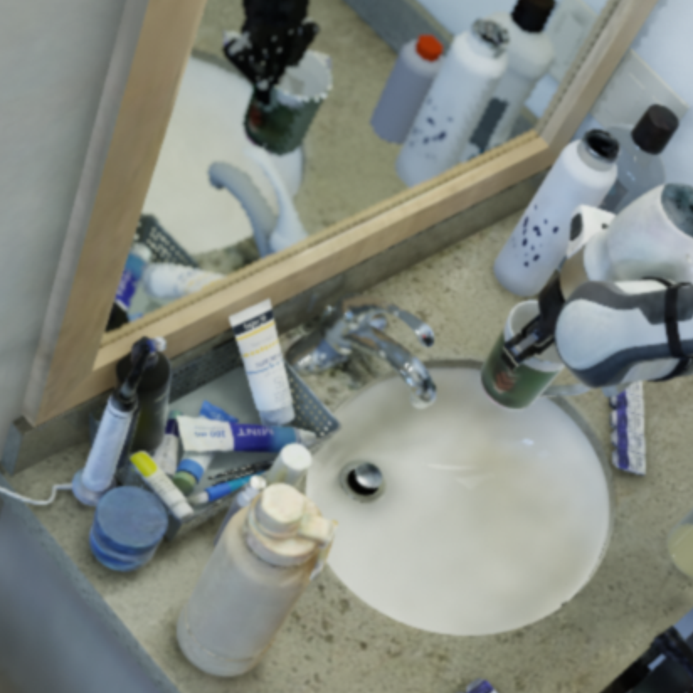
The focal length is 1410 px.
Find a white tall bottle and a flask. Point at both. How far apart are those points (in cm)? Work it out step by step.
White tall bottle: pixel (535, 263), depth ≈ 178.1 cm
Flask: pixel (236, 636), depth ≈ 131.1 cm
Gap across the image ≈ 50.6 cm
Depth gap = 178.1 - 131.1 = 47.0 cm
Distance = √(gap across the image² + depth gap²) = √(50.6² + 47.0²) = 69.1 cm
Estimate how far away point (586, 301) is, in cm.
129.2
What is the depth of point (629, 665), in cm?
158.6
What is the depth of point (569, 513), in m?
1.780
